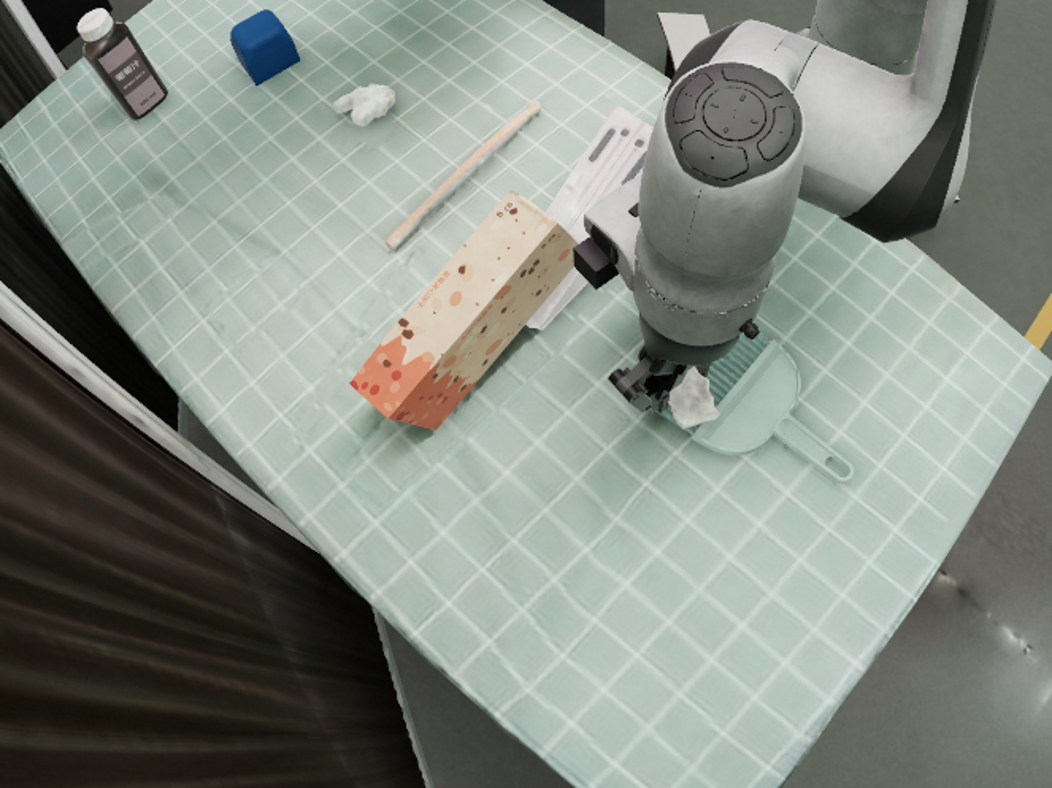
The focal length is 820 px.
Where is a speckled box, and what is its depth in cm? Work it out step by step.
Location: (475, 292)
Edges: (384, 415), (550, 217)
Apparent span = √((550 − 384)² + (415 − 217)²) = 258 px
True span ≈ 20.5 cm
Depth = focal length × true span ÷ apparent span = 820 × 20.5 ÷ 258 = 65.2 cm
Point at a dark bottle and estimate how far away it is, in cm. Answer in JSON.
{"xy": [143, 83], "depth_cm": 84.9}
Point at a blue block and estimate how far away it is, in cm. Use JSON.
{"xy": [257, 46], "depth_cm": 86.4}
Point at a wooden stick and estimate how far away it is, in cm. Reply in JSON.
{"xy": [470, 168], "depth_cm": 83.0}
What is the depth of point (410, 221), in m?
0.798
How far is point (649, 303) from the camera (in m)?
0.512
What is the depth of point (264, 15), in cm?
88.0
